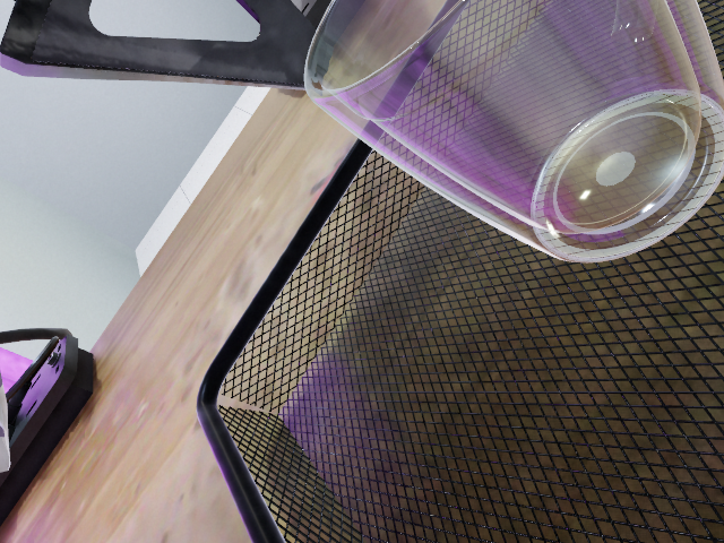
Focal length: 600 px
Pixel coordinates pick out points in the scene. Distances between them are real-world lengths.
<question>How far apart, point to point, are the spot at x=63, y=359 and the spot at x=5, y=514? Roughly is fine. Reply in plain English.</question>
<answer>About 13 cm, straight-line.</answer>
<question>Guess how far the spot at x=281, y=122 is from the lens. Roughly is fine. Reply in plain English.</question>
<answer>I'd say 42 cm.</answer>
<question>I'd like the distance from the camera to the spot at x=105, y=369. Roughly is fine. Reply in plain English.</question>
<answer>Depth: 45 cm.</answer>
<question>Is the spot at x=63, y=359 less than 110 cm from the camera? (yes/no)</question>
<answer>Yes.</answer>
<question>Compute the depth of the spot at x=5, y=450 in camera coordinates. Roughly is fine. Reply in plain English.</question>
<answer>Maybe 8 cm.</answer>
<question>How far is the spot at x=285, y=197 from the spot at x=5, y=450? Roughly is fine. Reply in plain English.</question>
<answer>Just about 28 cm.</answer>
<question>Who's farther from the camera here, the spot at x=34, y=29 or the spot at x=5, y=514? Reply in plain English.</question>
<answer>The spot at x=5, y=514, it's more distant.</answer>
